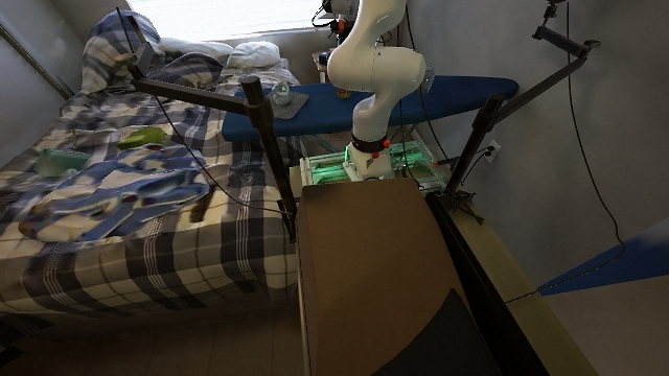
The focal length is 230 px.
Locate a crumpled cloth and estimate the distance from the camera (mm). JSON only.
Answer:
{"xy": [281, 92], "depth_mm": 1033}

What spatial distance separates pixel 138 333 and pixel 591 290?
8.366 ft

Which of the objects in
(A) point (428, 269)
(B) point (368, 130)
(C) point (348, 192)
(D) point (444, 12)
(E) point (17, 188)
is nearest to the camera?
(A) point (428, 269)

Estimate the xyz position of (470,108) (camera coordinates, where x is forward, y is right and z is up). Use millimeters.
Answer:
(1027, 604, 354)

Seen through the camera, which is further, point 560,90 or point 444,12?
point 444,12

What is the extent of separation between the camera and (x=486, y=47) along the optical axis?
122.8 cm

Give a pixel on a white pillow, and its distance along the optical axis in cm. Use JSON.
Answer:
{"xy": [263, 51], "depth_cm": 175.9}

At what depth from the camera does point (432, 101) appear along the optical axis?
101.9cm

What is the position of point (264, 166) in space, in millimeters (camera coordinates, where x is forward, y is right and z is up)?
(1072, -321, 99)

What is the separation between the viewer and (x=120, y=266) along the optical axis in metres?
0.800

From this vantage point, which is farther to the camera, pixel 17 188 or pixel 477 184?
pixel 477 184

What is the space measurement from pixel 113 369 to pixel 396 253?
1.650m

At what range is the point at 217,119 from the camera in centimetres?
131.4

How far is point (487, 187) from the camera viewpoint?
136.3 cm

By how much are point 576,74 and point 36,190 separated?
217.8 centimetres

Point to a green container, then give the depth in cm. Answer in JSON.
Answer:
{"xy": [63, 160], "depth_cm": 104.3}

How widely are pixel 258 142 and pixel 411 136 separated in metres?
1.639

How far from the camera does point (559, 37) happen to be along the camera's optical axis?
0.771m

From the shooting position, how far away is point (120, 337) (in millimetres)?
1278

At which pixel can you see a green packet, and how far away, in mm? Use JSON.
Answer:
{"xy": [156, 133], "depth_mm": 1137}

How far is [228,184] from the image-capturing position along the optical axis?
3.186 feet
